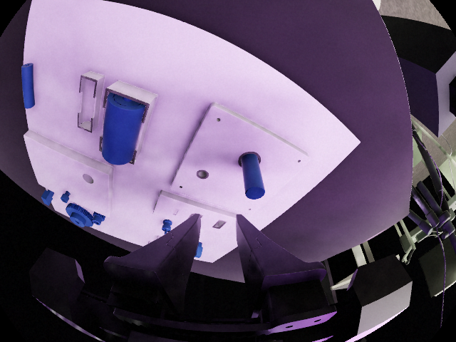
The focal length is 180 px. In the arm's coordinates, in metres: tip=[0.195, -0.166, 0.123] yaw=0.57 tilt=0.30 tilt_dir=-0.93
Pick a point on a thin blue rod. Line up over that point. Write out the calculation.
Thin blue rod: pixel (33, 101)
Spot straight below the gripper: (219, 167)
Error right in the image: about -0.206 m
Error up in the image: about 0.101 m
Image right, in the arm's axes = (cos(yaw), sin(yaw)) = (cos(0.57), sin(0.57)) = (0.842, 0.540)
Image up, in the arm's axes = (-sin(yaw), cos(yaw)) = (-0.540, 0.842)
Move = error right * image right + error up * image up = -0.206 * (0.842, 0.540) + 0.101 * (-0.540, 0.842) = (-0.228, -0.026) m
New position = tip + move = (0.195, -0.166) + (-0.228, -0.026) = (-0.033, -0.192) m
Length of the move = sqrt((-0.228)^2 + (-0.026)^2) = 0.229 m
Already lined up (within 0.02 m)? 0.229 >= 0.02, so no
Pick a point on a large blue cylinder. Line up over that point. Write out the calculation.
Large blue cylinder: pixel (117, 145)
Spot straight below the gripper: (219, 167)
Error right in the image: about -0.081 m
Error up in the image: about 0.046 m
Image right, in the arm's axes = (cos(yaw), sin(yaw)) = (cos(0.57), sin(0.57)) = (0.842, 0.540)
Image up, in the arm's axes = (-sin(yaw), cos(yaw)) = (-0.540, 0.842)
Move = error right * image right + error up * image up = -0.081 * (0.842, 0.540) + 0.046 * (-0.540, 0.842) = (-0.093, -0.005) m
New position = tip + move = (0.195, -0.166) + (-0.093, -0.005) = (0.102, -0.171) m
Length of the move = sqrt((-0.093)^2 + (-0.005)^2) = 0.093 m
Already lined up (within 0.02 m)? 0.093 >= 0.02, so no
